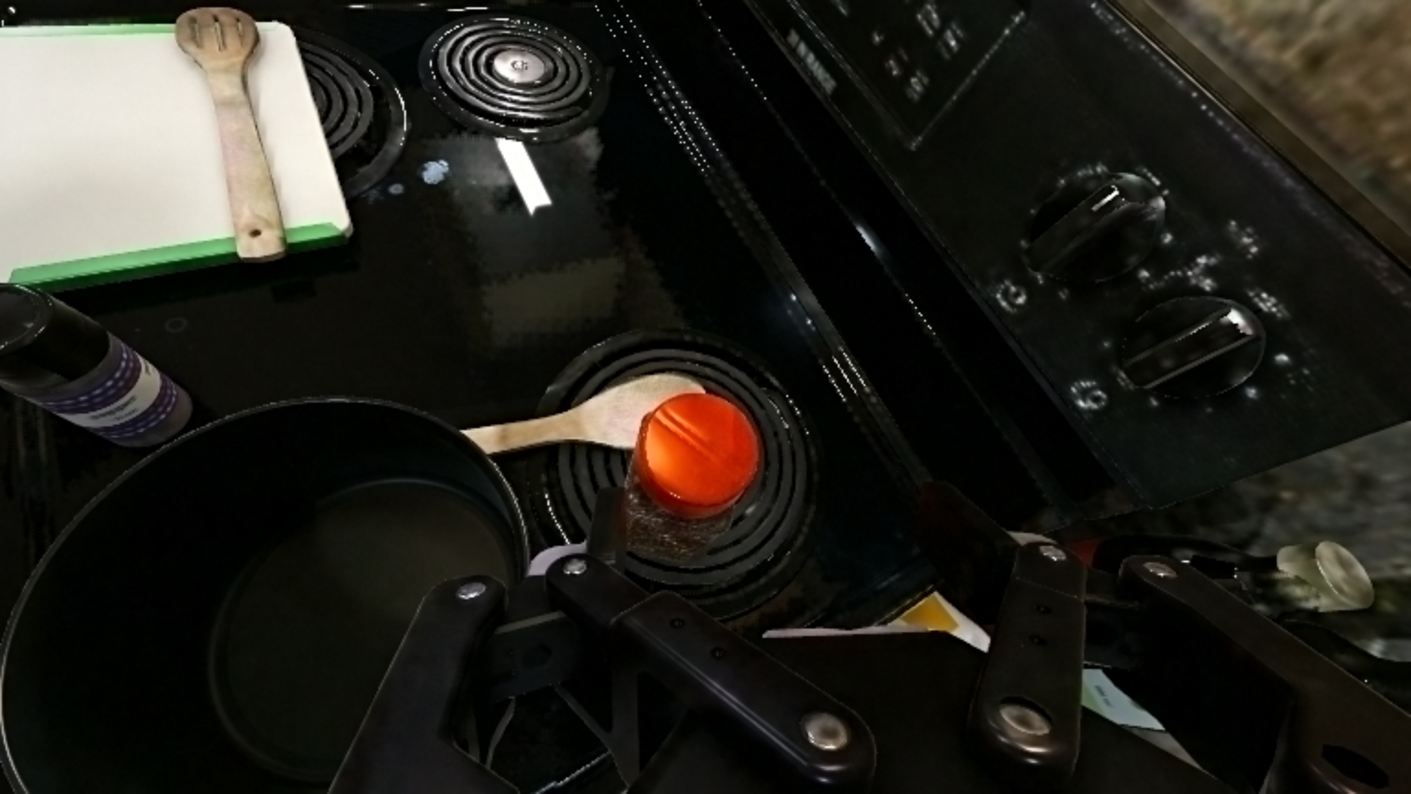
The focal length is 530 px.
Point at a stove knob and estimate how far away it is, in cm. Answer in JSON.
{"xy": [1092, 234], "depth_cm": 26.0}
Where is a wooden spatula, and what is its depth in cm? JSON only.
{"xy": [243, 138], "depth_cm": 40.7}
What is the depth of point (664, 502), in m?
0.242
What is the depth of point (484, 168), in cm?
48.8
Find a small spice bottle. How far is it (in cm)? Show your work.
Pixel: (124, 408)
Edges: (82, 426), (123, 343)
Apparent size = √((123 − 82)² + (426 − 343)²) = 93 px
Real size ≈ 5.2 cm
Distance = focal length × real size ÷ apparent size = 530 × 5.2 ÷ 93 = 29.6 cm
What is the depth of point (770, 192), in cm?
50.7
